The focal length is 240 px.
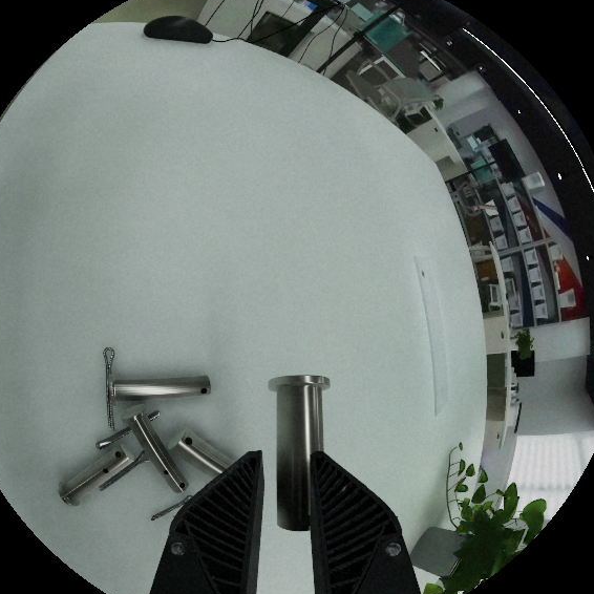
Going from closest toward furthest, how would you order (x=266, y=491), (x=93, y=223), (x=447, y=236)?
1. (x=93, y=223)
2. (x=266, y=491)
3. (x=447, y=236)

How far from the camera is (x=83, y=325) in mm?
102

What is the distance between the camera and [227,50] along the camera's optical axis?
0.728ft

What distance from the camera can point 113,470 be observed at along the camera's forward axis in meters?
0.081

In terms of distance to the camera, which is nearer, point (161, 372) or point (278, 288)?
point (161, 372)

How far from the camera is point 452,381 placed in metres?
0.410

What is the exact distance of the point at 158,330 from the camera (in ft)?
0.435

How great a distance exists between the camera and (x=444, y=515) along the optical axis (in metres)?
0.384

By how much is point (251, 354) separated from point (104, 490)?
155 mm

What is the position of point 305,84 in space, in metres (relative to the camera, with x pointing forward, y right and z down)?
(0.315, 0.022, -0.398)

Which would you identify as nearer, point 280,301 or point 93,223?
point 93,223

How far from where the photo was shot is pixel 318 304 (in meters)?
0.216

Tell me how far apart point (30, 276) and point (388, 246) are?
391 mm

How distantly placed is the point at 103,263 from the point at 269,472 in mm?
199

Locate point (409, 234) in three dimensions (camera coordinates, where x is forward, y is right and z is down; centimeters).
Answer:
(37.8, 20.2, -11.2)

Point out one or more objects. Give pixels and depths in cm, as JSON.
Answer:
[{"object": "green plant", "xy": [470, 470], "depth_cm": 33.8}, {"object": "white strip", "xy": [423, 274], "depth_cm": 37.0}]

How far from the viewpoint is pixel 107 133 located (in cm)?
12.0

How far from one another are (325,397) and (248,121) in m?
0.303
